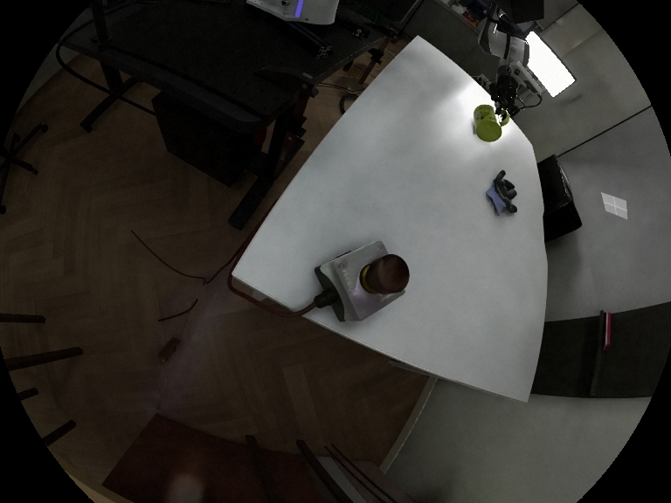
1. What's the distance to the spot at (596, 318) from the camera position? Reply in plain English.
The camera is separated from the spot at (596, 318) by 495 millimetres.
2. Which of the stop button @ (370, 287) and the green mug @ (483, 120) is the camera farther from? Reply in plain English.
Between the green mug @ (483, 120) and the stop button @ (370, 287), the one that lies farther from the camera is the green mug.
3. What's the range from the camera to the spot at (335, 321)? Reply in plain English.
The spot at (335, 321) lies at roughly 302 millimetres from the camera.
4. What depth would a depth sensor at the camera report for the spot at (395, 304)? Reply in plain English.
Along the camera's viewing axis, the spot at (395, 304) is 339 millimetres out.
